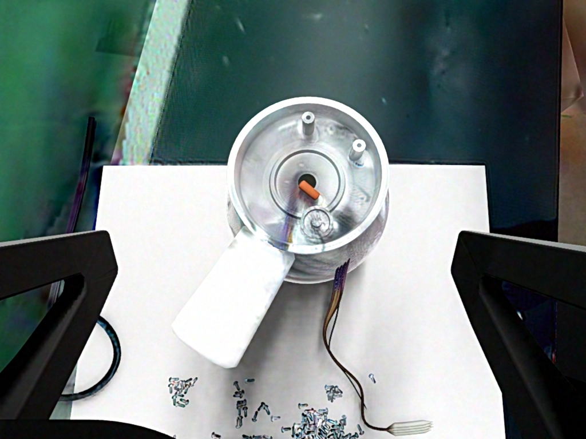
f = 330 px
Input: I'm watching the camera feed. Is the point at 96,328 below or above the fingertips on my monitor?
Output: below
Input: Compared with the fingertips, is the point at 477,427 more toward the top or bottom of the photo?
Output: bottom
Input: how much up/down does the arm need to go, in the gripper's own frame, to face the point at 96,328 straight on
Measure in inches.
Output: 6in down
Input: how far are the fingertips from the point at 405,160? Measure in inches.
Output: ~10in
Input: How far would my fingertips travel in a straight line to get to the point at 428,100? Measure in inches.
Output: ~11in
